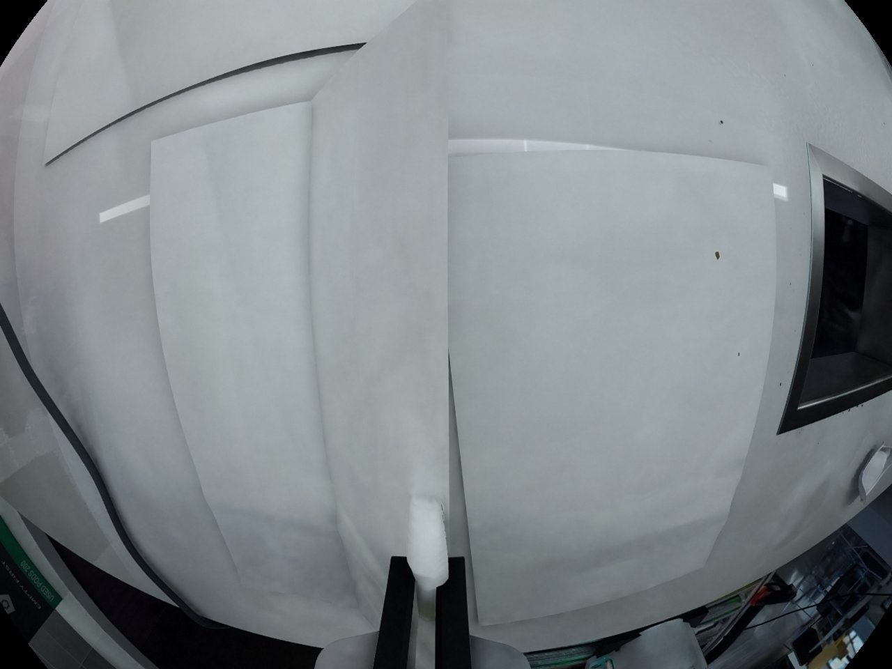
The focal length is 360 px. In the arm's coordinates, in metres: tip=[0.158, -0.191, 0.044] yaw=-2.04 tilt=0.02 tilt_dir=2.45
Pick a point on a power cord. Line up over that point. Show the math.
Power cord: at (195, 616)
Going straight down, the gripper lands at: (436, 439)
Error right in the image ≈ -0.238 m
Error up in the image ≈ -0.228 m
Image right, in the arm's axes = (cos(yaw), sin(yaw)) = (cos(-2.04), sin(-2.04)) = (-0.452, -0.892)
Image up, in the arm's axes = (-sin(yaw), cos(yaw)) = (0.892, -0.452)
Move = error right × image right + error up × image up = -0.238 × (-0.452, -0.892) + (-0.228) × (0.892, -0.452) = (-0.096, 0.315) m
Target = tip + move = (0.158, -0.191) + (-0.096, 0.315) = (0.062, 0.124) m
Distance to move = √((-0.096)² + 0.315²) = 0.329 m
Already lined up (within 0.02 m)? 0.329 ≥ 0.02, so no
